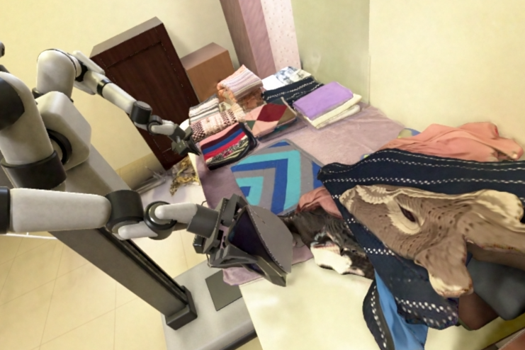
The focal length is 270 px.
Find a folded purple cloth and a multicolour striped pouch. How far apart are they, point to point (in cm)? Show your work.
Folded purple cloth: pixel (322, 106), depth ≈ 105.4 cm
Multicolour striped pouch: pixel (232, 139), depth ≈ 117.4 cm
Difference across the image ≈ 37.3 cm
Depth difference = 117.4 - 105.4 = 12.0 cm
Distance = √(difference across the image² + depth difference²) = √(37.3² + 12.0²) = 39.2 cm
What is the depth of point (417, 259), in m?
0.42
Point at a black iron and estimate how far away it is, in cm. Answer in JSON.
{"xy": [254, 235], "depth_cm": 47.0}
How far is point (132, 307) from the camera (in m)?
1.68
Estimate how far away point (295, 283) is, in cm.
67.0
